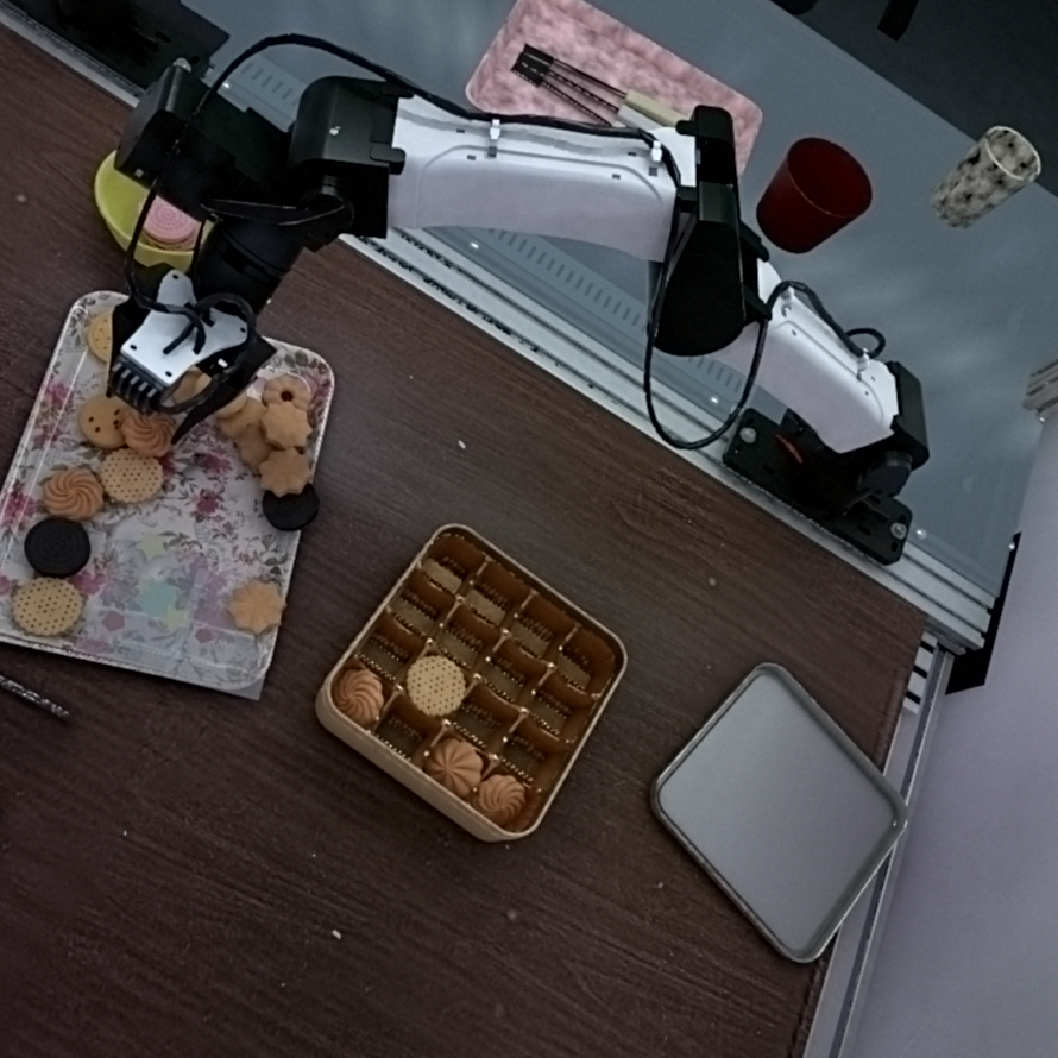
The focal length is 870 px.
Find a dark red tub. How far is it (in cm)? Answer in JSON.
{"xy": [837, 191], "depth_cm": 95.1}
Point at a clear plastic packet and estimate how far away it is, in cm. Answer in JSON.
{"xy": [132, 605], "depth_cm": 64.6}
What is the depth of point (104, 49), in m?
0.782
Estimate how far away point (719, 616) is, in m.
0.786
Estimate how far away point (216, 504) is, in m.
0.689
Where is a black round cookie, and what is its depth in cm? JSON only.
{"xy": [48, 555], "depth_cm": 63.1}
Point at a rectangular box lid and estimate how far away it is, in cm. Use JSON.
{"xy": [786, 820], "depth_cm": 73.5}
